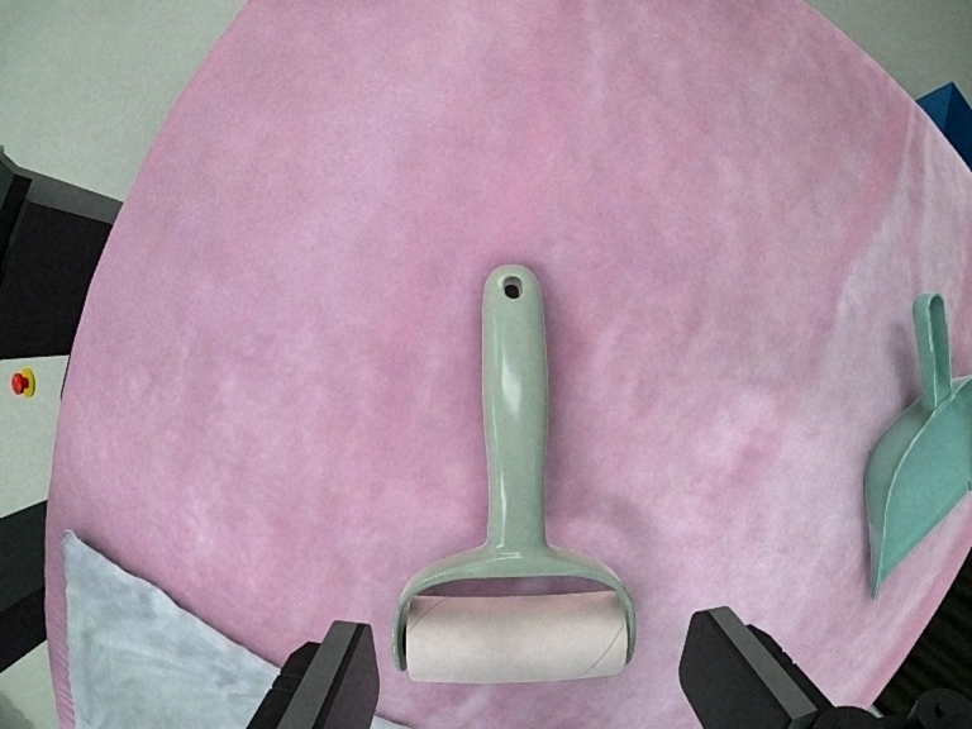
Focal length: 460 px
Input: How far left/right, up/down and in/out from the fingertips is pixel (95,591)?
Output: Left 28.5 centimeters / down 10.9 centimeters / forward 12.2 centimeters
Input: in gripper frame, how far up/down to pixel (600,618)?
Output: Down 6.2 centimeters
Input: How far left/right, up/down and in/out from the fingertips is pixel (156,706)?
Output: Left 27.3 centimeters / down 22.3 centimeters / forward 12.7 centimeters
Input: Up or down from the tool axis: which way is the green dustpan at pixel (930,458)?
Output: Down
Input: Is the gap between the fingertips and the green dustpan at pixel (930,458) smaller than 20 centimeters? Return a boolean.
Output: False
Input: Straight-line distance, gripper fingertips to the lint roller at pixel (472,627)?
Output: About 11.7 centimeters
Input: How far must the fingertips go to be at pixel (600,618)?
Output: About 12.3 centimeters
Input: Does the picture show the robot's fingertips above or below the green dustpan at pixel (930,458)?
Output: Below
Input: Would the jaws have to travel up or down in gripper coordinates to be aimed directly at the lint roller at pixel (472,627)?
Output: Down
